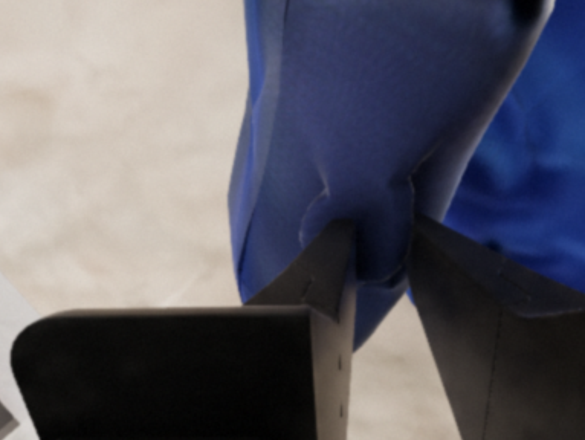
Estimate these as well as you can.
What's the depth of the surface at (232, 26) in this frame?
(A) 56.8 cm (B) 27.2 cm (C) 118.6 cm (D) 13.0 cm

B

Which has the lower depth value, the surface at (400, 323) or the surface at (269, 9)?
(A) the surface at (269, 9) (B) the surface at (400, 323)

A

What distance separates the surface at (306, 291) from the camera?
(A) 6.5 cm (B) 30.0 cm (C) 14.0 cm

A

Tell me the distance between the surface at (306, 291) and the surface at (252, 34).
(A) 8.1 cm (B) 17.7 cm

A

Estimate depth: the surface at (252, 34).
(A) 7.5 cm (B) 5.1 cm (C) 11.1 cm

C

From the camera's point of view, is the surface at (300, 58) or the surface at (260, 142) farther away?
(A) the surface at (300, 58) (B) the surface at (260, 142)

B

